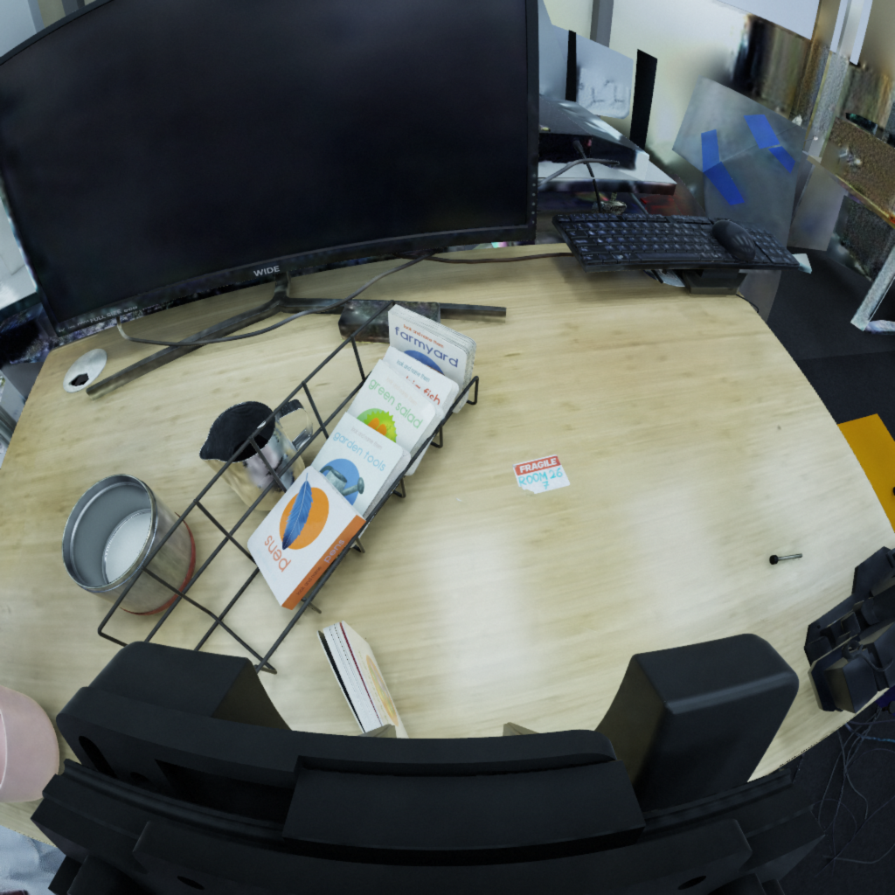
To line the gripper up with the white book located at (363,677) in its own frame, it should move 5.2 cm left and 6.9 cm down.
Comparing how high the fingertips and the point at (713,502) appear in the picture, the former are lower.
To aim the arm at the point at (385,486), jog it 5.2 cm left and 0.3 cm up.
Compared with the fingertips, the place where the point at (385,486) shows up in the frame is higher.
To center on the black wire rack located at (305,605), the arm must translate left.
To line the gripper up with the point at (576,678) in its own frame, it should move 10.5 cm right and 13.7 cm down.
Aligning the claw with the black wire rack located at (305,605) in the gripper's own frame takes 10.8 cm left and 6.7 cm down.
